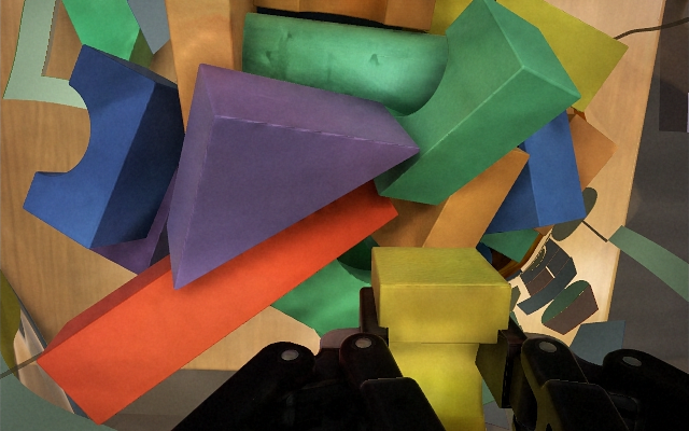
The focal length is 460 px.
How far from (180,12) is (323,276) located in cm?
13.6

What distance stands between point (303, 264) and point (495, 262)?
0.248m

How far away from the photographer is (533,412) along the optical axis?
0.116 meters

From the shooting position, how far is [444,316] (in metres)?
0.129

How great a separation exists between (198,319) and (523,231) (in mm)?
255

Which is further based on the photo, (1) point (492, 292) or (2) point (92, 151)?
(2) point (92, 151)

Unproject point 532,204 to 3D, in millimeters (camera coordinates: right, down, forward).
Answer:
(92, -6, 223)

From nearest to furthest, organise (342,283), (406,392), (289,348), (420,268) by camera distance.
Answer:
(406,392) < (289,348) < (420,268) < (342,283)

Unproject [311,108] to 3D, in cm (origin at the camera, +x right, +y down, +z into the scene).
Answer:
(-1.1, -3.7, 15.9)

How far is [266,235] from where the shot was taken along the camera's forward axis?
6.61 inches

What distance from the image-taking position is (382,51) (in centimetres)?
18.3

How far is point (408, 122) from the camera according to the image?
0.178 meters

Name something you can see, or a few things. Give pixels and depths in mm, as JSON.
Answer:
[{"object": "blue arch", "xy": [126, 125], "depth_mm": 179}, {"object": "purple block", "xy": [250, 134], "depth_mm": 138}, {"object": "green arch", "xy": [464, 130], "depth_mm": 161}]

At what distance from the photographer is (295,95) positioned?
163 millimetres

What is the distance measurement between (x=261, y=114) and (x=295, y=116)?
0.013 metres

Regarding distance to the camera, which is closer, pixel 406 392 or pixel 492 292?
pixel 406 392

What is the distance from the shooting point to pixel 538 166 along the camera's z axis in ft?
0.758

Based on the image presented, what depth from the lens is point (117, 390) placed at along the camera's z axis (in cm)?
18.0
